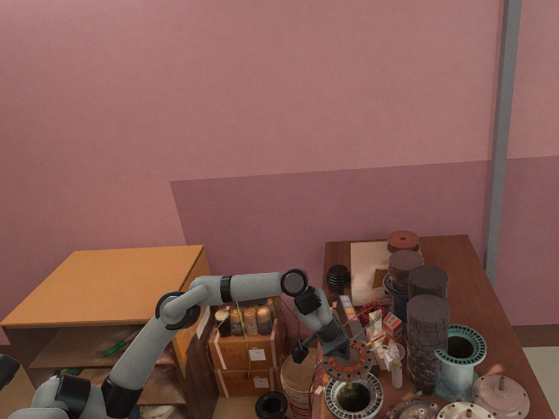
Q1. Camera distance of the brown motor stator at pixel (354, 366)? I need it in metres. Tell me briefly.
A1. Close to 1.07m.

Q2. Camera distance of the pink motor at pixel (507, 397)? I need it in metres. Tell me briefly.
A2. Close to 1.19m.

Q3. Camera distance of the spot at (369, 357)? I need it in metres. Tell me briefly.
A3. Close to 1.10m.

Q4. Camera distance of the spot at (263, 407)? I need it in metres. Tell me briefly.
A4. Close to 2.13m.

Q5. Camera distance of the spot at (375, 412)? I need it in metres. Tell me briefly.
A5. Close to 1.11m.

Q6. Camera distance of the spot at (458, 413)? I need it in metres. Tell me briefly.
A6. Close to 1.15m.

